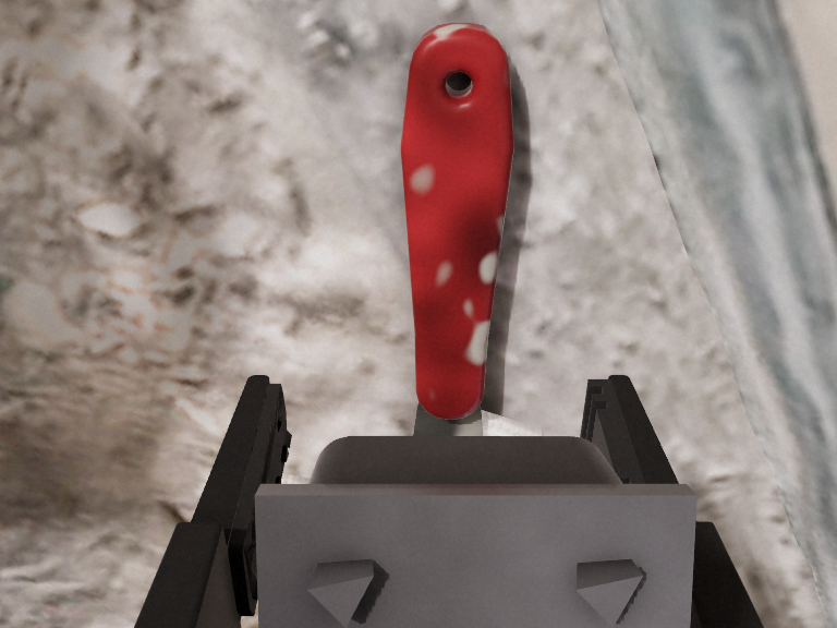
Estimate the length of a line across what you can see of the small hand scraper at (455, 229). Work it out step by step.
Physical size: about 2.3 cm
Endpoints: (406, 229), (503, 229)
Size in the image = 503 - 406 = 97 px
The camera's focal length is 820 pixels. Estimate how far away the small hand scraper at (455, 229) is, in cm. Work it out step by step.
Depth = focal length * physical size / size in the image = 820 * 2.3 / 97 = 19.4 cm
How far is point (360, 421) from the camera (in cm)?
24.3
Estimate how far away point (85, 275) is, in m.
0.214
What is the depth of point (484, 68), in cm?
17.5
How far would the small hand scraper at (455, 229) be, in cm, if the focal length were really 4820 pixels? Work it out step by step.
Depth = focal length * physical size / size in the image = 4820 * 2.3 / 97 = 114.3 cm
